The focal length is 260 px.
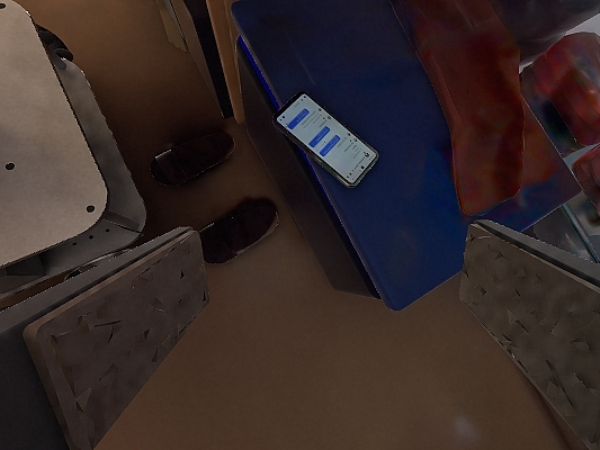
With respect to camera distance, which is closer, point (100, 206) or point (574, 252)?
point (100, 206)

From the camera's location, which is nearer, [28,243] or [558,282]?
[558,282]

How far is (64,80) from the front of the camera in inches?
25.41

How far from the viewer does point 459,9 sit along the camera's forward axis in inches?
18.01

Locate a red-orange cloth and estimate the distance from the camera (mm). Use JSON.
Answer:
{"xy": [454, 54], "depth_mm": 445}

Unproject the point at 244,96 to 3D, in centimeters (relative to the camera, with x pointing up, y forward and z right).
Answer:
(30.4, 62.1, -12.3)

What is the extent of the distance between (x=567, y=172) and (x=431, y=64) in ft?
1.113

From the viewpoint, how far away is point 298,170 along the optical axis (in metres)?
0.502

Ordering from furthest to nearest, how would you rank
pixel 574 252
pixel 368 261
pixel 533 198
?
pixel 574 252 > pixel 533 198 > pixel 368 261

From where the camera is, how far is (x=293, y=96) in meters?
0.431

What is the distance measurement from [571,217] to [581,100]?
0.823 ft

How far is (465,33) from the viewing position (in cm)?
44.9

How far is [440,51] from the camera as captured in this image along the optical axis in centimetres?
44.7

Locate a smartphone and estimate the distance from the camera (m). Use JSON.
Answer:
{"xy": [324, 147], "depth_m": 0.405}

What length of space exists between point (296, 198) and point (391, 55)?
0.346 m

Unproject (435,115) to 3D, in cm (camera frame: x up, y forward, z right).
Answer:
(20.1, 45.0, 25.1)

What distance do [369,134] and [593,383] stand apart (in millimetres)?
440

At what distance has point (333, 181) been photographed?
40.7 centimetres

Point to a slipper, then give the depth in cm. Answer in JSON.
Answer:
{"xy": [184, 160], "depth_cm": 78.4}

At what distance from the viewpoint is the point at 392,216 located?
0.403 m
